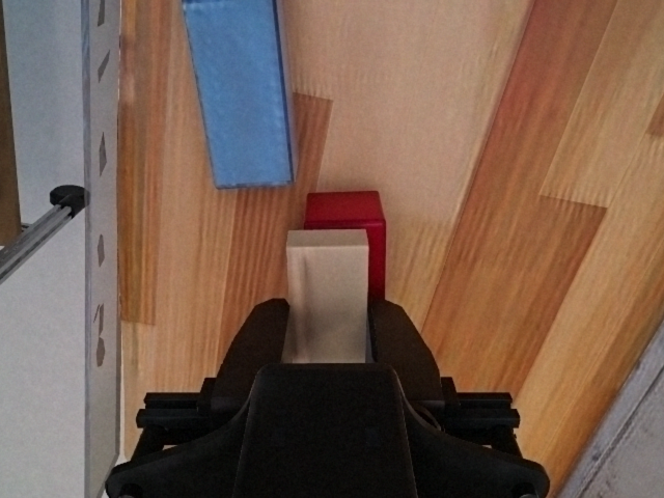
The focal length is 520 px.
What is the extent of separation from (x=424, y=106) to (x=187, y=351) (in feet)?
0.503

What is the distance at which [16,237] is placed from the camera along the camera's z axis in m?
0.622

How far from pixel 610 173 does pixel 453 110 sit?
69 mm

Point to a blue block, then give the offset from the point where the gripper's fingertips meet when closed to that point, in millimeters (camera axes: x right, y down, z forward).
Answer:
[261, 140], offset (-22, -62, -10)

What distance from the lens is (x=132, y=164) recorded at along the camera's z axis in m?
0.201

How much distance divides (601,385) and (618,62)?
0.506 ft

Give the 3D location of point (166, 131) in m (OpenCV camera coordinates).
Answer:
(-0.063, -0.045, 0.195)

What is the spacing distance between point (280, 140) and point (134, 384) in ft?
0.510

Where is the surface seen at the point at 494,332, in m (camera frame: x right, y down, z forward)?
(0.075, 0.039, 0.240)

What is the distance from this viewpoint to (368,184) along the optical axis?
0.206 metres

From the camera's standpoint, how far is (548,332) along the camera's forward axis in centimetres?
24.0

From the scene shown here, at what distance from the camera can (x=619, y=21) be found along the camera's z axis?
0.179 m

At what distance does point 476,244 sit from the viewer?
218mm

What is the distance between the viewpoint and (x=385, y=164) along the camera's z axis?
202 mm

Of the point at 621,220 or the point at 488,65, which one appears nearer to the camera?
the point at 488,65

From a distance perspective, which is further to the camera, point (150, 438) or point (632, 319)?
point (632, 319)

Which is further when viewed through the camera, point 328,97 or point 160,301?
point 160,301

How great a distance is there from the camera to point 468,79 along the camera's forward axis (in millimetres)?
187
